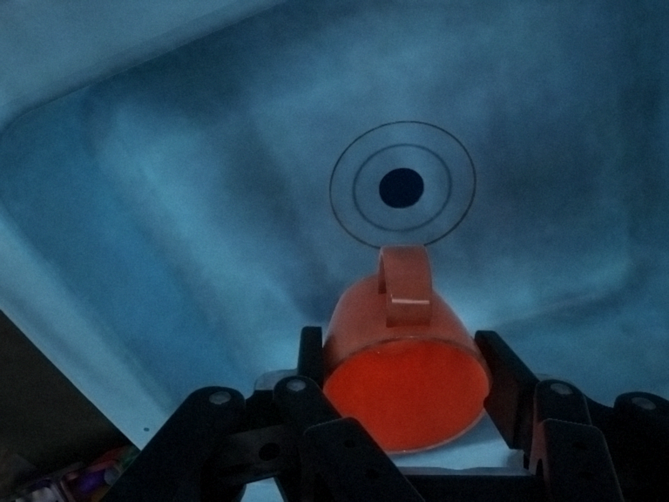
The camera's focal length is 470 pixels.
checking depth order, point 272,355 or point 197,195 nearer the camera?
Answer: point 197,195
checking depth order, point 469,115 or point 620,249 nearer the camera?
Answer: point 469,115
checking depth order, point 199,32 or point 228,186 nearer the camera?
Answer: point 199,32
